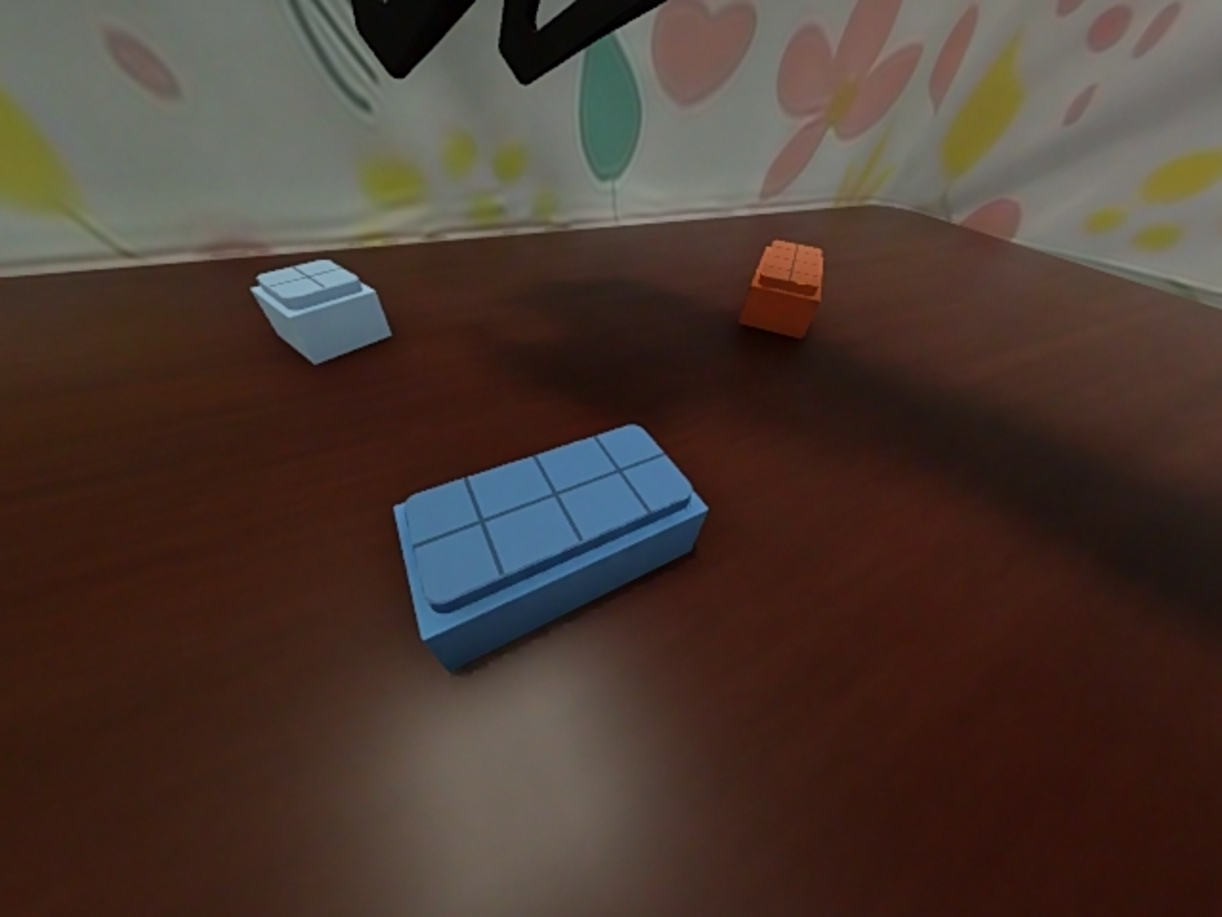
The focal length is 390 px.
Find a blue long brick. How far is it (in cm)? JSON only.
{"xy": [470, 574], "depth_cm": 7.0}
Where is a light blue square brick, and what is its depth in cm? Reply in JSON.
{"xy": [321, 310], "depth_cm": 14.0}
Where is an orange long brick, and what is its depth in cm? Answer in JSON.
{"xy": [799, 277], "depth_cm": 18.1}
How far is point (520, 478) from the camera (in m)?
0.086
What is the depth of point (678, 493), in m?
0.086
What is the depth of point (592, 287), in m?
0.213
